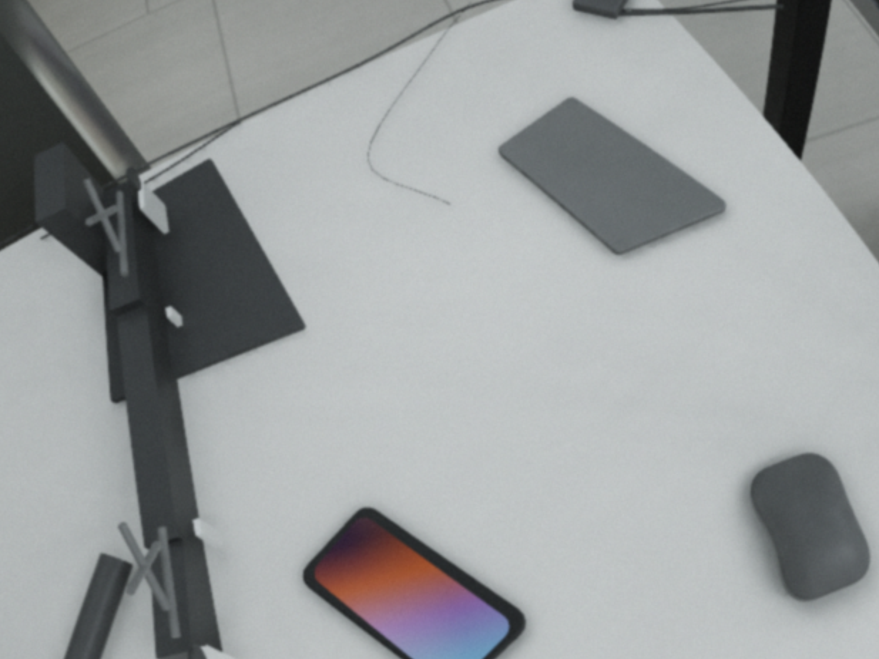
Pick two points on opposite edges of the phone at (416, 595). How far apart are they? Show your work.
Actual size ≈ 7.3 cm
Endpoints: (381, 643), (445, 558)
Size in pixels = sqrt((445 - 381)^2 + (643 - 558)^2) = 106 px
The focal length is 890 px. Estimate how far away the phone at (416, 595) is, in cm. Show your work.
Depth = focal length * actual size / size in pixels = 890 * 7.3 / 106 = 61.3 cm
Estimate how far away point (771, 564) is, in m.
0.53
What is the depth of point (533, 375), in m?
0.64
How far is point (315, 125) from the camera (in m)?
0.80
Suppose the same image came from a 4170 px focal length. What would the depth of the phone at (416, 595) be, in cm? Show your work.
Depth = focal length * actual size / size in pixels = 4170 * 7.3 / 106 = 287.2 cm
